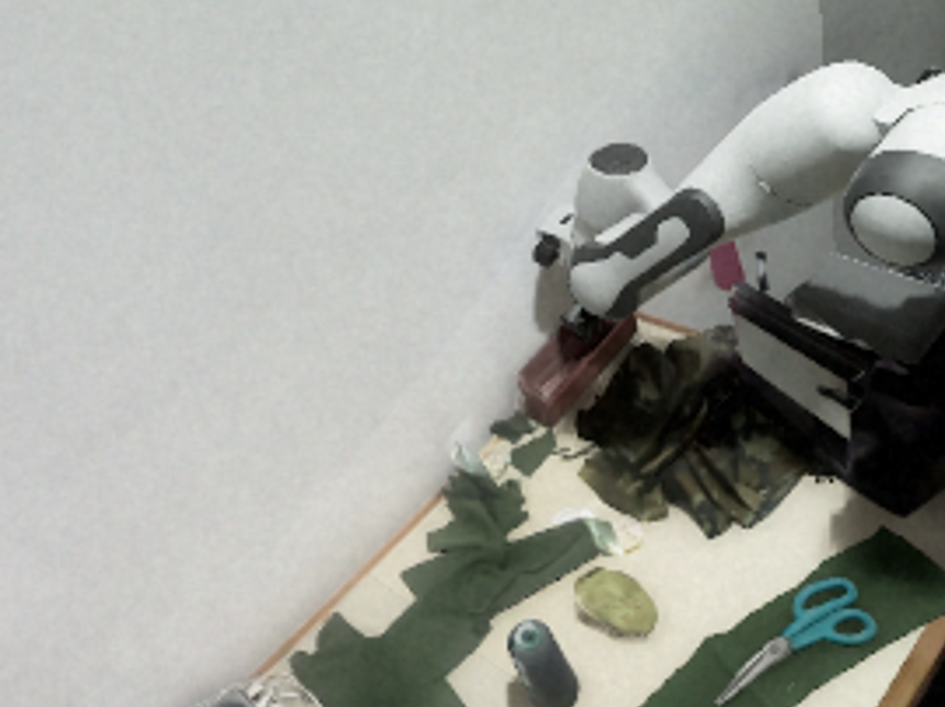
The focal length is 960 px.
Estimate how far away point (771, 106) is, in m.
0.878
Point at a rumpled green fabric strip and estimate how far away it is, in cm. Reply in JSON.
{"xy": [428, 631], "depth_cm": 118.9}
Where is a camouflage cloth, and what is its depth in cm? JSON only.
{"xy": [656, 418], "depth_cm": 129.9}
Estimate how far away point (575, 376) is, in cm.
139.9
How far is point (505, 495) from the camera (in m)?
1.323
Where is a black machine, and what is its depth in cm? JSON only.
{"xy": [841, 320], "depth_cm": 109.3}
